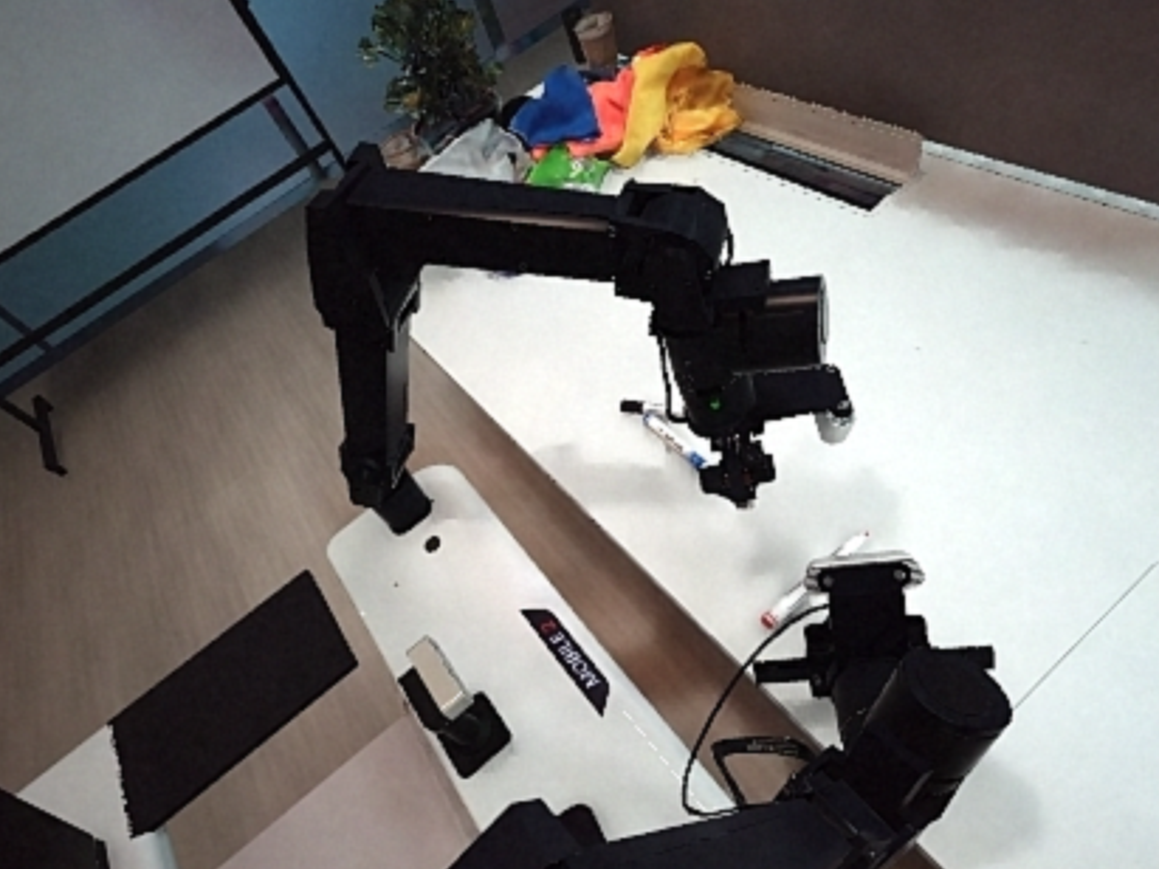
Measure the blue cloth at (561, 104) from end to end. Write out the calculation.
Actual size ≈ 12.1 cm
Endpoints: (519, 110), (592, 100)
Apparent size = sqrt((592 - 519)^2 + (110 - 100)^2) = 74 px
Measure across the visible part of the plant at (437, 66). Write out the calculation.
Actual size ≈ 16.5 cm
Endpoints: (386, 93), (476, 46)
Apparent size = sqrt((476 - 386)^2 + (93 - 46)^2) = 102 px
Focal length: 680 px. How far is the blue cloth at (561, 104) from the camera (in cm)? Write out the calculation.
Depth = focal length * actual size / apparent size = 680 * 12.1 / 74 = 111.2 cm
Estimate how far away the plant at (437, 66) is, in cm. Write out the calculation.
Depth = focal length * actual size / apparent size = 680 * 16.5 / 102 = 110.0 cm
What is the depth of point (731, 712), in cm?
134.1
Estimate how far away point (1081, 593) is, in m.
0.570
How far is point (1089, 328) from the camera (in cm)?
71.1
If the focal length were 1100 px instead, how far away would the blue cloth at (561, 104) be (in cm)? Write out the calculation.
Depth = focal length * actual size / apparent size = 1100 * 12.1 / 74 = 179.9 cm
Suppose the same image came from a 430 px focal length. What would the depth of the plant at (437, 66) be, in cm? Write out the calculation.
Depth = focal length * actual size / apparent size = 430 * 16.5 / 102 = 69.6 cm
